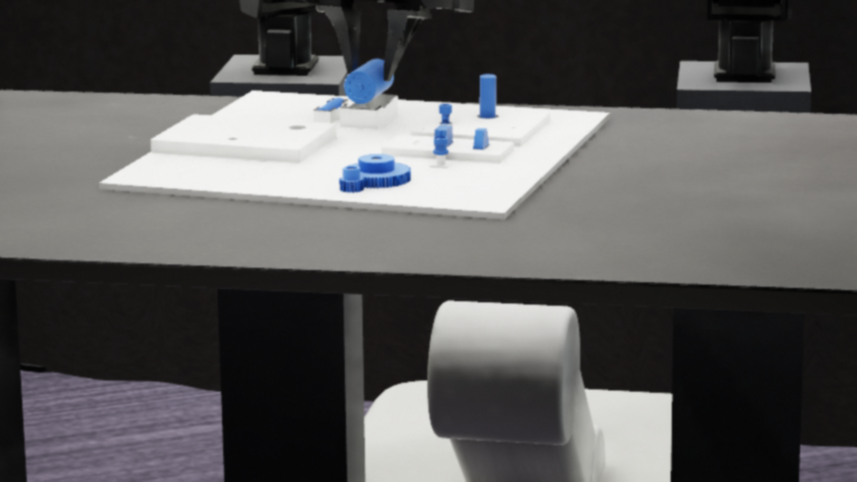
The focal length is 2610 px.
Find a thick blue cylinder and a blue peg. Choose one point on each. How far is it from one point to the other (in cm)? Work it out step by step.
Thick blue cylinder: at (365, 87), depth ≈ 255.6 cm
Blue peg: at (485, 106), depth ≈ 256.0 cm
Gap in the image plane ≈ 12.0 cm
Depth gap = 256.0 − 255.6 = 0.4 cm
Total distance = √(gap in the image plane² + depth gap²) = √(12.0² + 0.4²) = 12.0 cm
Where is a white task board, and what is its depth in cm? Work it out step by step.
Position in the image: (292, 161)
Opposite edges: (157, 135), (560, 165)
Apparent span = √((560 − 157)² + (165 − 135)²) = 404 px
Physical span ≈ 38.7 cm
Depth = focal length × physical span ÷ apparent span = 2610 × 38.7 ÷ 404 = 250.0 cm
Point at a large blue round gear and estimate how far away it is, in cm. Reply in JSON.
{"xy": [373, 169], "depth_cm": 235.8}
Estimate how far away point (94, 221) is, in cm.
227.8
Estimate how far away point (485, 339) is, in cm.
273.9
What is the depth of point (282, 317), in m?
2.87
